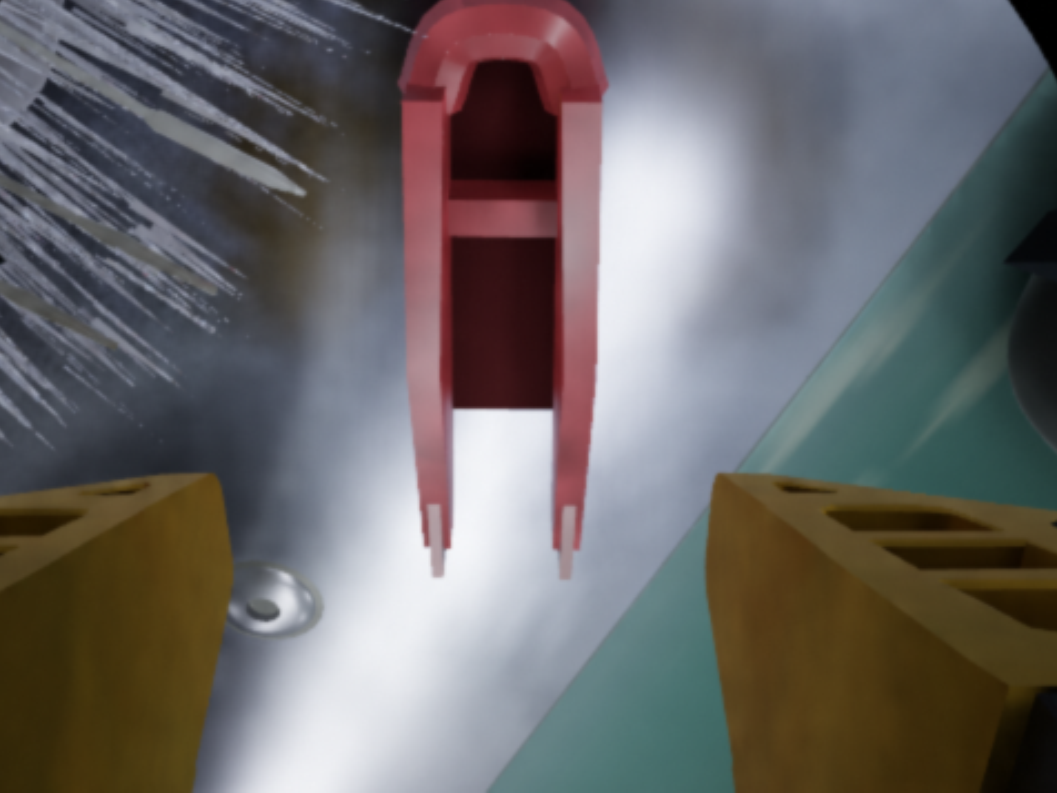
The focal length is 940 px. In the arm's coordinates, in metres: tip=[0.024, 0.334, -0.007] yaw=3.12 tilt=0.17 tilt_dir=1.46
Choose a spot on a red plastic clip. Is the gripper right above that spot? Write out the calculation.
Red plastic clip: pixel (480, 347)
Where the gripper would land: (476, 394)
Error right in the image ~ 0.002 m
Error up in the image ~ 0.010 m
Image right, in the arm's axes = (cos(yaw), sin(yaw)) = (cos(3.12), sin(3.12)) = (-1.000, 0.022)
Image up, in the arm's axes = (-sin(yaw), cos(yaw)) = (-0.022, -1.000)
Move = error right * image right + error up * image up = 0.002 * (-1.000, 0.022) + 0.010 * (-0.022, -1.000) = (-0.002, -0.010) m
Target = tip + move = (0.024, 0.334) + (-0.002, -0.010) = (0.022, 0.324) m
Length of the move = sqrt((-0.002)**2 + (-0.010)**2) = 0.010 m
Lined up (within 0.02 m)? 0.010 < 0.02, so yes
